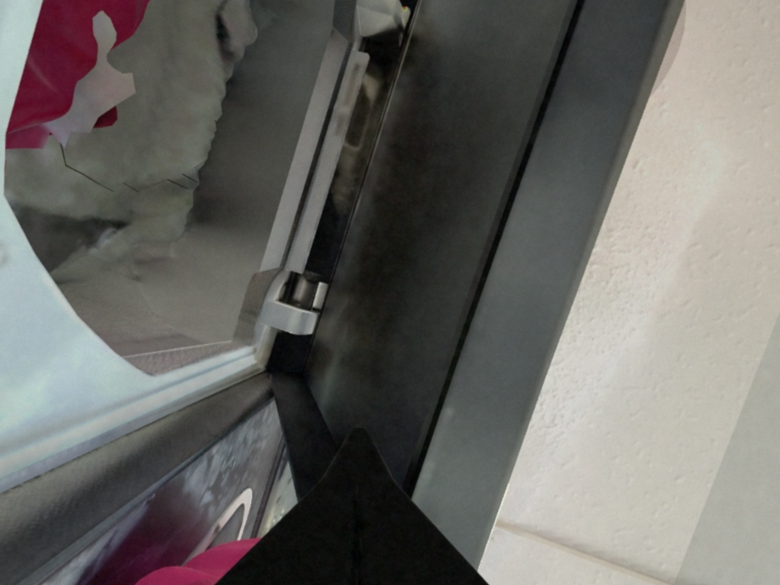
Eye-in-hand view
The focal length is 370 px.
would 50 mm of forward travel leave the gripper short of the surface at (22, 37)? No
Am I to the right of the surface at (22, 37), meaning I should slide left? Yes
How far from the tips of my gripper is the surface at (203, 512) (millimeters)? Roughly 158 mm
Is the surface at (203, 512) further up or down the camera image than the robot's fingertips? Down
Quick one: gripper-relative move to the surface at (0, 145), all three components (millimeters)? 95 mm to the left, 83 mm up, 14 mm forward
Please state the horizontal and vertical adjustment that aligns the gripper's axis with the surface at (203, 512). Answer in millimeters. 91 mm to the left, 112 mm down
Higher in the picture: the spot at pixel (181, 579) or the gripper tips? The gripper tips
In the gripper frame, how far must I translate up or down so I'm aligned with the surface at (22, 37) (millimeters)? 109 mm up
